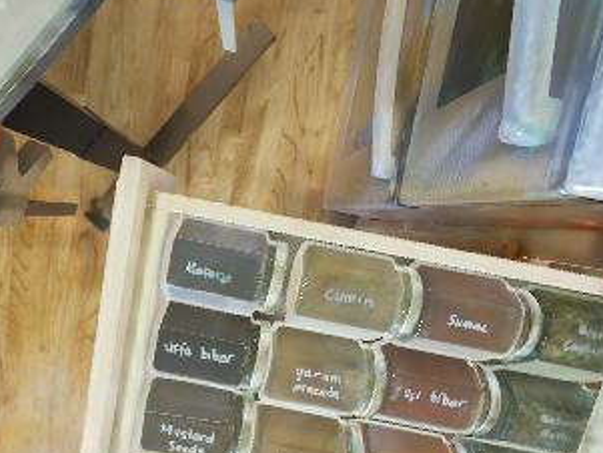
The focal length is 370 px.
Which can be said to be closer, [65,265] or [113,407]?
[113,407]

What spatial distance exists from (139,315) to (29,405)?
46.98 inches

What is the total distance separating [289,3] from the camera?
3.689 ft

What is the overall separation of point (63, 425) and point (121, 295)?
47.47 inches

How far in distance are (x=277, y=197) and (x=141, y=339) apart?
0.88 m

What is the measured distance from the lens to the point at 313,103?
1.14m

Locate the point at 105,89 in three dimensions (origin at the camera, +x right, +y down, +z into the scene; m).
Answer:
(-0.580, -0.390, 1.042)

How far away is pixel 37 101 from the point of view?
40.1cm

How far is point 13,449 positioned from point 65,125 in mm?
1222

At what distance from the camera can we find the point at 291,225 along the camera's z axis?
0.941ft

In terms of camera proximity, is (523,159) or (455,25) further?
(455,25)

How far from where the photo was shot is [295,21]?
1.13 m

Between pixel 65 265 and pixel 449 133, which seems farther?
pixel 65 265

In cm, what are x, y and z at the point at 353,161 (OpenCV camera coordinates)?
(9.5, -12.5, 82.6)

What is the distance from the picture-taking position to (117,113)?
1049 mm

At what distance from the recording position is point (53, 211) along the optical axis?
474 millimetres

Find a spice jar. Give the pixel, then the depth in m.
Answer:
[165,407], 0.287 m

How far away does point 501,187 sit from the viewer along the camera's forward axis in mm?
357
